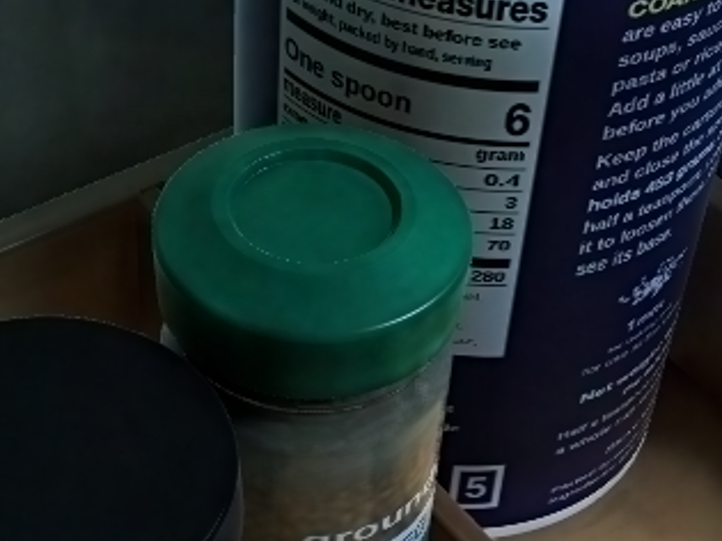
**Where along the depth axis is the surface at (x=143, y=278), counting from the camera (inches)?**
13.7

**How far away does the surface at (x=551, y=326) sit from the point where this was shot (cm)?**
29.4

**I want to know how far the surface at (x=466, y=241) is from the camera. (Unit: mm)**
225

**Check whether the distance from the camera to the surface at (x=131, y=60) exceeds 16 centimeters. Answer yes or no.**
yes

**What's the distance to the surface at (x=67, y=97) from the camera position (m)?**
0.342

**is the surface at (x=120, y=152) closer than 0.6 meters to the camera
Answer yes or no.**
yes

